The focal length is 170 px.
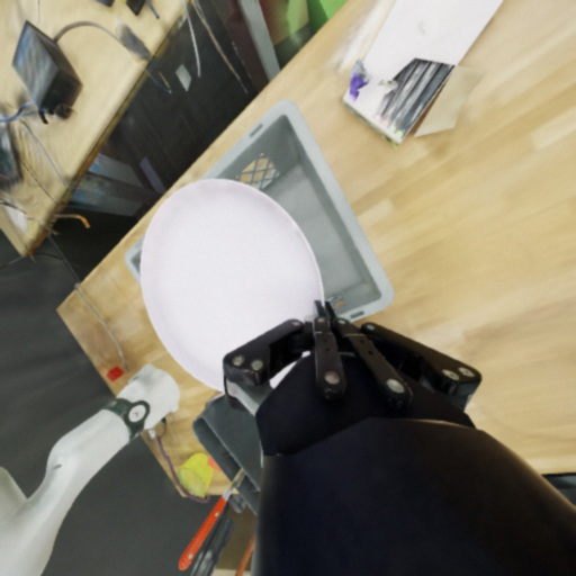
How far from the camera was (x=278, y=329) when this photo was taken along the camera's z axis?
11.1 centimetres

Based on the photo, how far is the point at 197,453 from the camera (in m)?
0.608

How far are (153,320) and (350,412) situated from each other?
0.906ft

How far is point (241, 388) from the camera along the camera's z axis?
0.258 feet

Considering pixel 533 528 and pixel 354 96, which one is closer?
pixel 533 528

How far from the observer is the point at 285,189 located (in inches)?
13.52

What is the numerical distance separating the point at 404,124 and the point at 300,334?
364 mm

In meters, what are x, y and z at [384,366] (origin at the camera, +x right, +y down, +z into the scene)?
(0.044, 0.036, 0.079)

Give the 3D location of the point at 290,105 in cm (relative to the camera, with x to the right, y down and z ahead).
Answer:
(0.3, -22.2, 21.0)

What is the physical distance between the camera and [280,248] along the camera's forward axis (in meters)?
0.177

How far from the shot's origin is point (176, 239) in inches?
8.74

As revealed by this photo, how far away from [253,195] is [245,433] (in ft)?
1.505

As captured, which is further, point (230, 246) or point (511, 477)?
point (230, 246)

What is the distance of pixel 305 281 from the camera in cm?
17.5

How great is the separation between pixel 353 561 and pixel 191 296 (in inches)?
9.88

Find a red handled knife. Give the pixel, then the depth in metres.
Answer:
(200, 533), 0.299 metres

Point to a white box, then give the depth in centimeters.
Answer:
(401, 101), 26.2 centimeters

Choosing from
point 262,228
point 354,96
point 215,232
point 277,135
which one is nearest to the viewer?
point 262,228

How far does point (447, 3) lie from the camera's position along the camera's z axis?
0.226 metres

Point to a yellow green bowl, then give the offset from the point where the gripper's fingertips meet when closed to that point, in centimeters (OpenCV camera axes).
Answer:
(198, 471), offset (-31.9, 56.9, 38.3)
